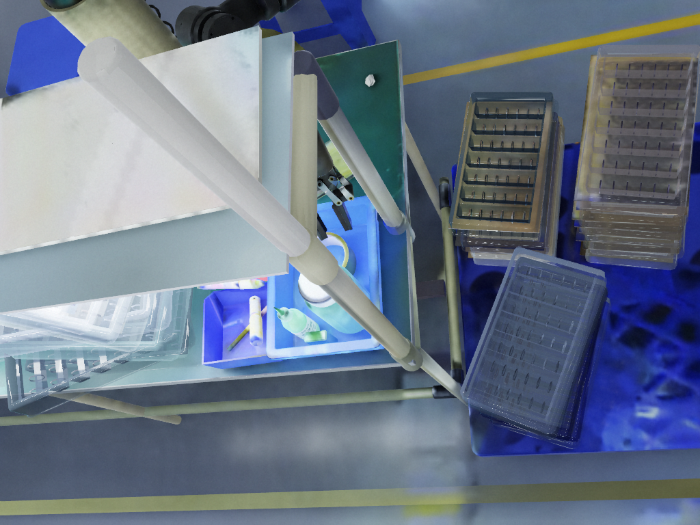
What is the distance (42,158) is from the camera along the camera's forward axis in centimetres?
77.4

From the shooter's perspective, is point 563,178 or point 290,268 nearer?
point 290,268

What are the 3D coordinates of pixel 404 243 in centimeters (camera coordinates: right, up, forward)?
(9.0, 3.2, 111.7)

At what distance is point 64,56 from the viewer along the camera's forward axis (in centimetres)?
200.1

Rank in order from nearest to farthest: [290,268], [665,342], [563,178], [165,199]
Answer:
[165,199] < [290,268] < [665,342] < [563,178]

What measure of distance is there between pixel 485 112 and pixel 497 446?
776 millimetres

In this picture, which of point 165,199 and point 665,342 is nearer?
point 165,199

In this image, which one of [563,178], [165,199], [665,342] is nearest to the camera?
[165,199]

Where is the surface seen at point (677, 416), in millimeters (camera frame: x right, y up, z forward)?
(699, -329, 1439)

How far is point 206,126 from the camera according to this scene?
2.333 ft

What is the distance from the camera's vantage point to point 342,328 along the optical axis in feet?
3.46

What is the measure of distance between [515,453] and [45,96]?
1201mm

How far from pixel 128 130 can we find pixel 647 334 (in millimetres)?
1231

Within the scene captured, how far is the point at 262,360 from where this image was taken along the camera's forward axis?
1.10 meters

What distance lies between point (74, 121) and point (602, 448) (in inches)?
48.88

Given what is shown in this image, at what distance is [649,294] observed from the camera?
60.68 inches

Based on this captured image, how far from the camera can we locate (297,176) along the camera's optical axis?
675 millimetres

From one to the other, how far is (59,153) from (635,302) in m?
1.27

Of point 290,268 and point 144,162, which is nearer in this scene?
point 144,162

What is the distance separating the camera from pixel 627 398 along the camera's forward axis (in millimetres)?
1482

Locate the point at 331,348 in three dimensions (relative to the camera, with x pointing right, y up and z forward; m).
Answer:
(-0.028, -0.129, 1.017)

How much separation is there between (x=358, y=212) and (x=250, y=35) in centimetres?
42.8

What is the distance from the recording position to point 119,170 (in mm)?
729
